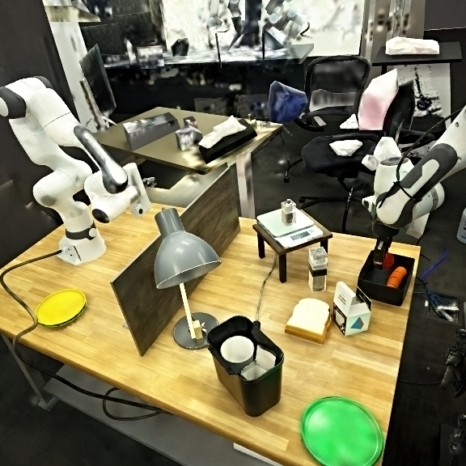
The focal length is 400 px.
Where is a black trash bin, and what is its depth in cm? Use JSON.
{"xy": [264, 390], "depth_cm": 92.4}
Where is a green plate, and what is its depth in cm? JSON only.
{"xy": [345, 421], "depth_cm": 92.9}
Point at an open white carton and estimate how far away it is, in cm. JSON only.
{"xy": [348, 312], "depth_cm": 109.9}
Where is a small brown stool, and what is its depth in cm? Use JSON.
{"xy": [326, 236], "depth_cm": 131.8}
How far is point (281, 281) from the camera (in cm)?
136.9
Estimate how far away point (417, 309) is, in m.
2.106
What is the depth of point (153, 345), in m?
1.224
